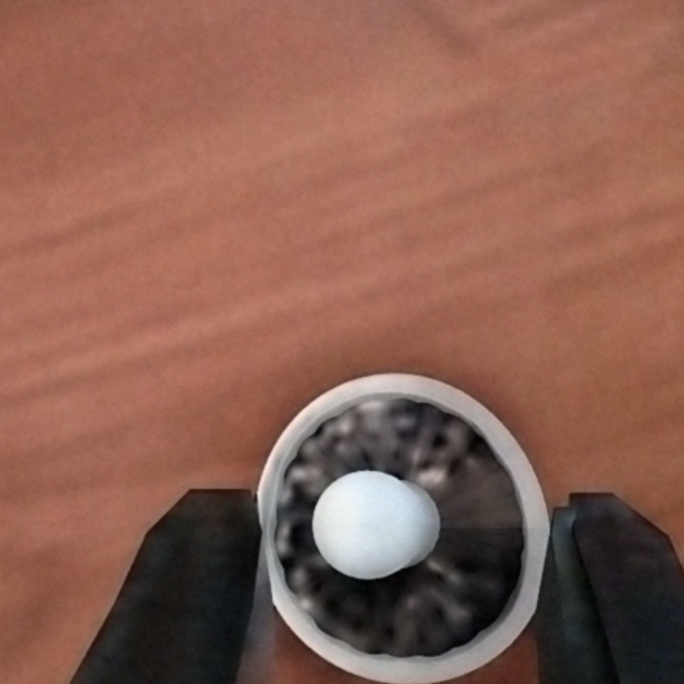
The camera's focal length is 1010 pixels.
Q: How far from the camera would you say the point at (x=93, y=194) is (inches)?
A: 7.1 in
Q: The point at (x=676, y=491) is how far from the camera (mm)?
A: 168 mm
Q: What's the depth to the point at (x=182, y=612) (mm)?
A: 104 mm
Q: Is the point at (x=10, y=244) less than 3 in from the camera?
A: no
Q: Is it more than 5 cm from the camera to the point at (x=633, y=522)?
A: yes
